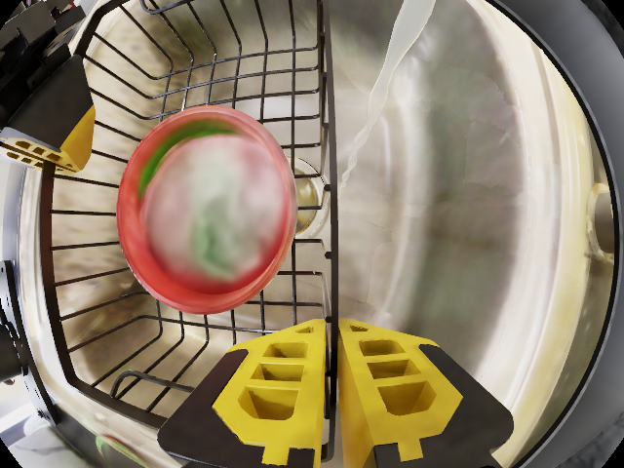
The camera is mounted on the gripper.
How far apart, point to point, are the spot at [216, 137] and the black wire basket at [60, 343]? Tell me briefly.
approx 16.5 cm
If I'm looking through this camera, how far away is the black wire basket at [60, 343]? Answer in a sentence.
The depth is 9.2 cm.
Not the pixel distance, the real one: how far is the spot at [79, 130] from the spot at [239, 463]? Tell me briefly.
Just about 16.2 cm.
What distance is the spot at [239, 463] from the camera at? Answer in a sentence.
It's 2.4 cm away.
distance from the spot at [136, 183] to the spot at [370, 419]? Tell me briefly.
Roughly 17.1 cm.
depth check: the spot at [269, 351] vs the spot at [136, 183], which is farther
Answer in a sentence.
It's the spot at [136, 183].
From where this photo was taken, how far away is the spot at [216, 137]? Answer in a sentence.
It's roughly 14.1 cm from the lens.
